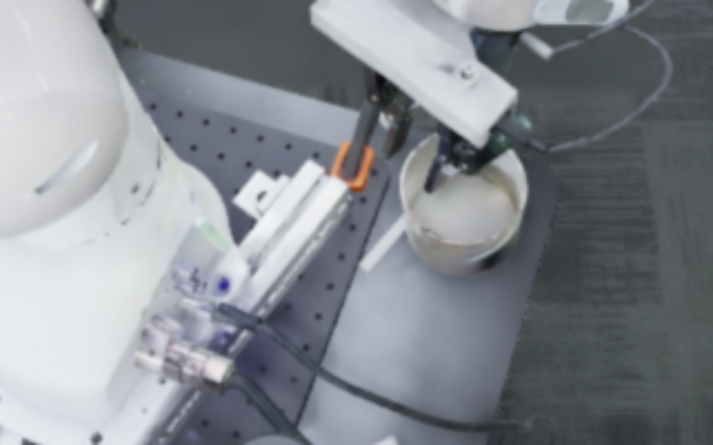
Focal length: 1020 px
Seen from the camera, the surface at (678,386) lies at a depth of 150.5 cm.
The surface at (127,303) sits 66.1 cm from the camera.
In this image, the depth of the surface at (7,323) is roughly 66.7 cm.
By my estimate, the surface at (683,74) is 168.5 cm from the camera.
